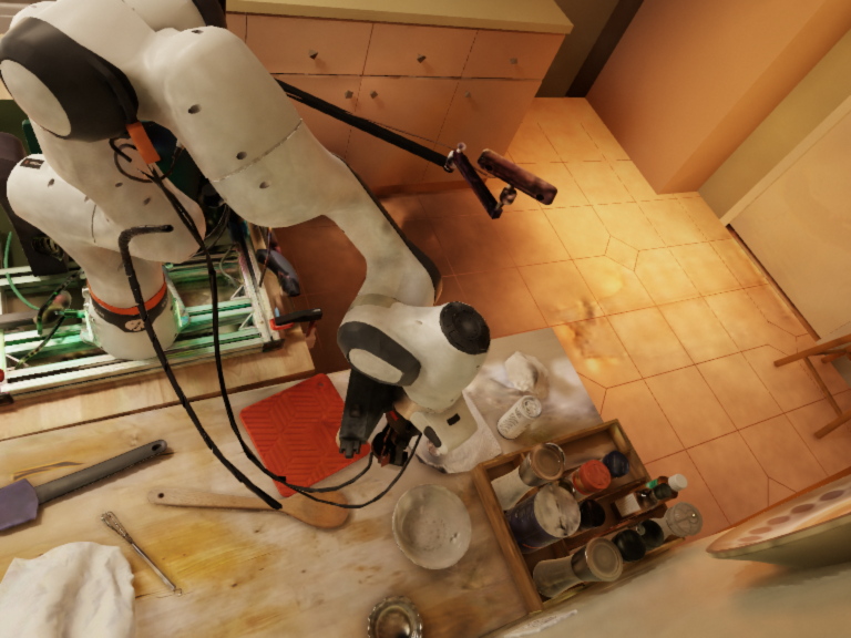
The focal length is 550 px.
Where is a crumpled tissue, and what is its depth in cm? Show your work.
Position in the image: (522, 372)
Edges: (509, 356), (548, 395)
Size in pixels = √((548 - 509)² + (395 - 356)²) = 55 px
True size ≈ 12.1 cm
Depth = focal length × true size / size in pixels = 550 × 12.1 / 55 = 121.0 cm
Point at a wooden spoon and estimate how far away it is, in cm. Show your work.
Position in the image: (162, 496)
Edges: (157, 488), (346, 516)
Size in pixels = √((346 - 157)² + (516 - 488)²) = 191 px
True size ≈ 31.5 cm
Depth = focal length × true size / size in pixels = 550 × 31.5 / 191 = 90.7 cm
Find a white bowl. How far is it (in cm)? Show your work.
Position in the image: (439, 528)
Edges: (402, 496), (463, 557)
Size in pixels = √((463 - 402)² + (557 - 496)²) = 86 px
True size ≈ 14.4 cm
Depth = focal length × true size / size in pixels = 550 × 14.4 / 86 = 92.1 cm
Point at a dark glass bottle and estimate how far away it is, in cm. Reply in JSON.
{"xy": [633, 501], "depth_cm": 105.7}
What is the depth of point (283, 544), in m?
0.913
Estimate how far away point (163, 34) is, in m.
0.491
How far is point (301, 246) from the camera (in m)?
2.430
